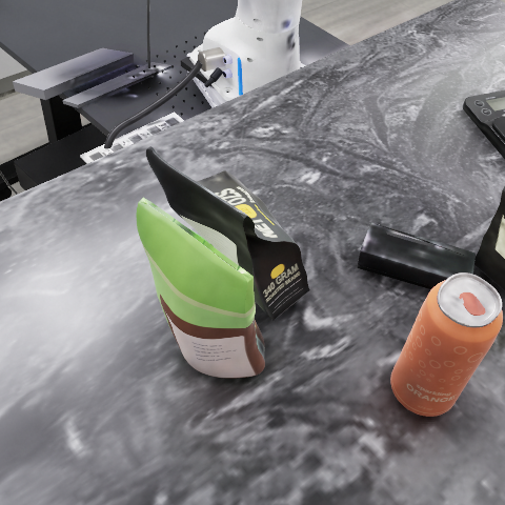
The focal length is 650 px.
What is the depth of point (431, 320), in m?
0.535
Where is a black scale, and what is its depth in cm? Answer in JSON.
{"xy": [504, 114], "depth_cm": 93.1}
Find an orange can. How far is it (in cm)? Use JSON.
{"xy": [448, 315], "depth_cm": 52.0}
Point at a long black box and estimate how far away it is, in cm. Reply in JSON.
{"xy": [399, 253], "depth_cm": 72.5}
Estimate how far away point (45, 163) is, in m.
1.842
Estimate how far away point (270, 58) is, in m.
1.125
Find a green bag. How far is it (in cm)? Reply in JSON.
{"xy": [213, 281], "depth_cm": 50.0}
